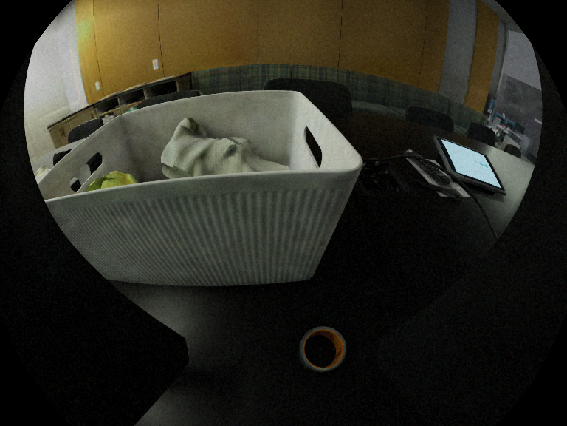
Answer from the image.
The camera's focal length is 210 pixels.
Q1. farther from camera: the surface at 243,232 than the paper sheet near 455,186?
[A] No [B] Yes
A1. A

Q2. The surface at 203,409 vs the tablet near 485,181, which is nearer the lens?
[A] the tablet near 485,181 [B] the surface at 203,409
A2. B

Q3. I'd like to know the distance between the tablet near 485,181 and the paper sheet near 455,186.
[A] 53 centimetres [B] 12 centimetres [C] 112 centimetres [D] 25 centimetres
A3. B

Q4. what depth is the surface at 374,281 at
[A] 8 centimetres [B] 14 centimetres [C] 5 centimetres [D] 24 centimetres
A4. D

